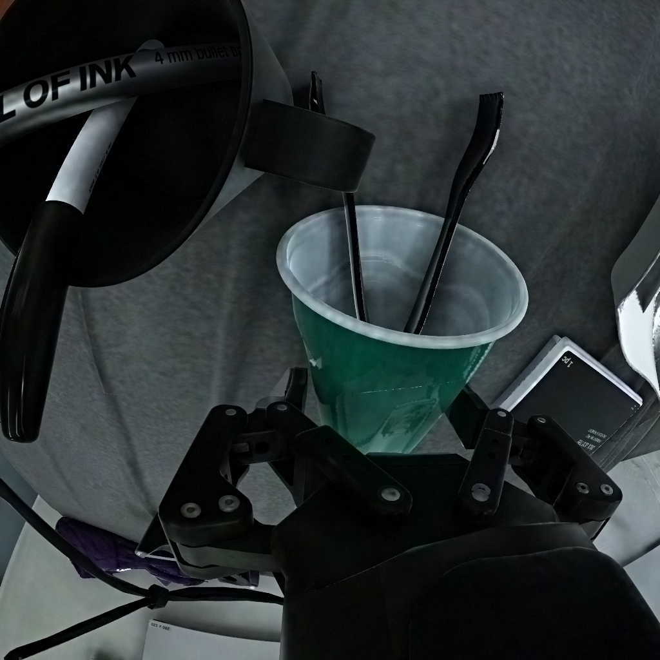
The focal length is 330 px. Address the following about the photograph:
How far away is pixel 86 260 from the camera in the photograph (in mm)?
70

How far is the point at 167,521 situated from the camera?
2.47 inches

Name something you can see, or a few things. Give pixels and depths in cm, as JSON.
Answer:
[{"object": "black plastic utensil", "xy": [491, 126], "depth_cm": 11.5}, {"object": "marker pen", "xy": [48, 95], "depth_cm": 4.4}]

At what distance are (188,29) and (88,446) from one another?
37.3 centimetres

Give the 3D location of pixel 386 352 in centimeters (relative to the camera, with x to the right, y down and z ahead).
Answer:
(1.7, 0.7, 9.6)

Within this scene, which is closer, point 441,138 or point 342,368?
point 342,368

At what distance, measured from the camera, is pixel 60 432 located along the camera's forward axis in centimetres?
26.6

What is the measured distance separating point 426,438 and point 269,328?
0.526 feet

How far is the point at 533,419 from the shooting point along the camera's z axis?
118 mm

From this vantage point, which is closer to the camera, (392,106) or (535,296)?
(392,106)

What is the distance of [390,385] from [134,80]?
122 mm

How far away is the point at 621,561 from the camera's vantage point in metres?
0.48

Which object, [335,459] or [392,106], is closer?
[335,459]

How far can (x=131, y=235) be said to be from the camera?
0.09m

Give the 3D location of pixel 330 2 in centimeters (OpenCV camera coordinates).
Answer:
(0.0, -14.2, 9.4)

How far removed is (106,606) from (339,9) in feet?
2.90

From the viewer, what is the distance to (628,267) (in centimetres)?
12.9

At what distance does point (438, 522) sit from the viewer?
0.07 m
